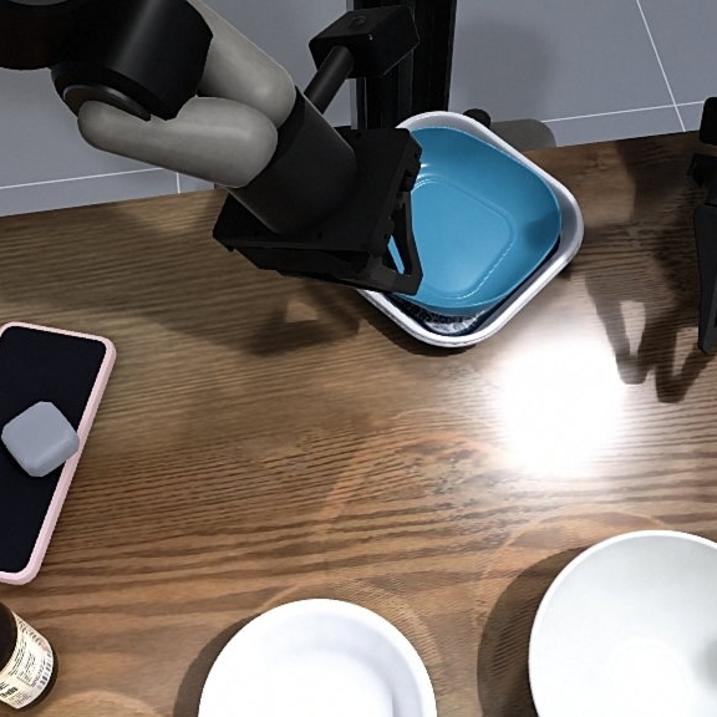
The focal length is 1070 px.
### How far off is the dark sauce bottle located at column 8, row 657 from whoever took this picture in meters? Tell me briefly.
Looks like 0.512 meters.

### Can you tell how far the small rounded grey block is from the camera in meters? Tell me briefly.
Roughly 0.619 meters from the viewpoint.

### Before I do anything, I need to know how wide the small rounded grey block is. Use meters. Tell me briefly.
Just about 0.036 meters.

